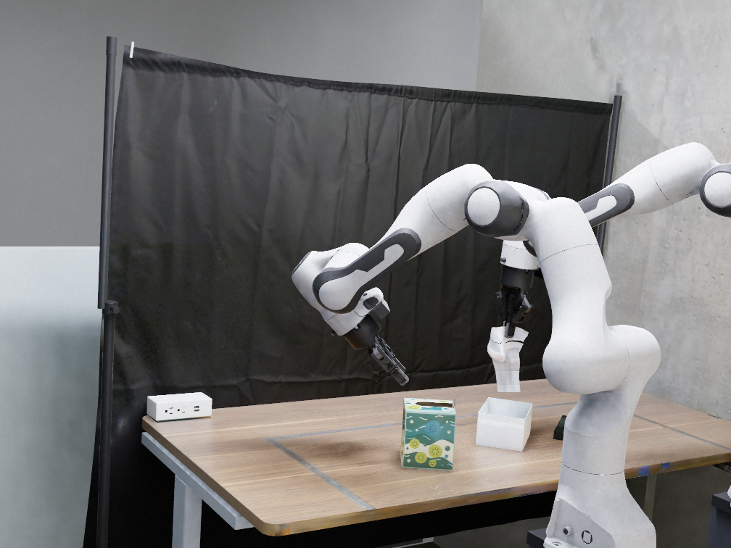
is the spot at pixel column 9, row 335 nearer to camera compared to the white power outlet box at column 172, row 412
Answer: No.
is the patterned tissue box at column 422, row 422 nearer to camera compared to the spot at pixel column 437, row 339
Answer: Yes.
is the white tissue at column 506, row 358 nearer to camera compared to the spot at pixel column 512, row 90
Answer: Yes.
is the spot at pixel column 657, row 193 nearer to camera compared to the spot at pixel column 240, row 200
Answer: Yes.
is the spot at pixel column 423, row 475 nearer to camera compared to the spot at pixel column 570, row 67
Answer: Yes.
